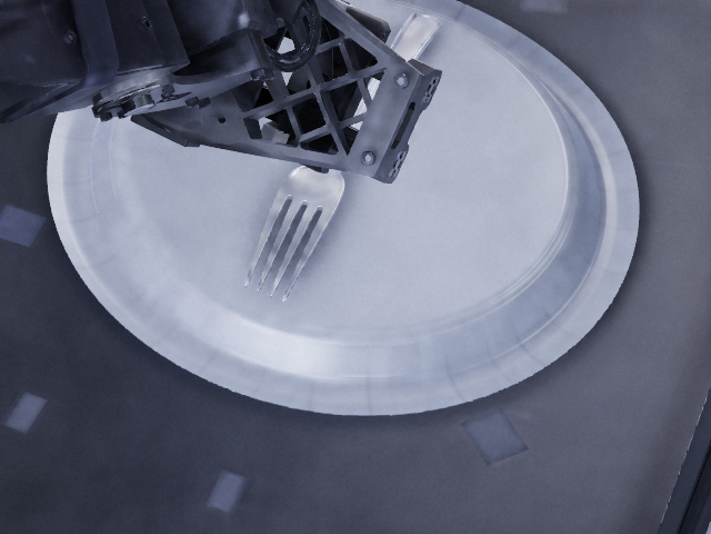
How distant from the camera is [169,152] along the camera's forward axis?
1095mm

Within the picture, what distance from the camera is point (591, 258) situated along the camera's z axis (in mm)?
1098

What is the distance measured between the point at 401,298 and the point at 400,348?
0.077ft

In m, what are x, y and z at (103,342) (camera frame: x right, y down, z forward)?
(-0.105, 0.031, 1.047)

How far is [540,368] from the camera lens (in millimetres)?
1057

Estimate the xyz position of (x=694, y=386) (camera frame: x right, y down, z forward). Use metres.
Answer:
(0.145, 0.051, 1.067)

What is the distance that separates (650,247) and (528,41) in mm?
131

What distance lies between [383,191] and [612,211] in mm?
106

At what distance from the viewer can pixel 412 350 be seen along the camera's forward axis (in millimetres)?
1046

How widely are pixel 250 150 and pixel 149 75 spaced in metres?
0.11

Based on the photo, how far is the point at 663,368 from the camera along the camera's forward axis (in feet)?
3.51

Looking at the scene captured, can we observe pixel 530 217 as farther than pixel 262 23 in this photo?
Yes

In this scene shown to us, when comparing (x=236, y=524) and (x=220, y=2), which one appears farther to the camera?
(x=236, y=524)

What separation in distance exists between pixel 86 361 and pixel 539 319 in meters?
0.19

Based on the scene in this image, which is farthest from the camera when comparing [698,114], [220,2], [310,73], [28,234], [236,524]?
[698,114]

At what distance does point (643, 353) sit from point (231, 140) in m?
0.28

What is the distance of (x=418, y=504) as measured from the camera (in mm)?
1011

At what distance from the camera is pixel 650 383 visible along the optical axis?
3.494ft

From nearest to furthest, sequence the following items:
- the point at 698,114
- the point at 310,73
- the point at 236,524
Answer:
the point at 310,73 < the point at 236,524 < the point at 698,114

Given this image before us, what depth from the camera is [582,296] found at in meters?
1.09

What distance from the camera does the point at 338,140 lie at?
0.87m

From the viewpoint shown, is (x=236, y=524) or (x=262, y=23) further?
(x=236, y=524)

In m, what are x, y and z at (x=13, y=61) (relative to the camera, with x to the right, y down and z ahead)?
(-0.098, -0.059, 0.718)
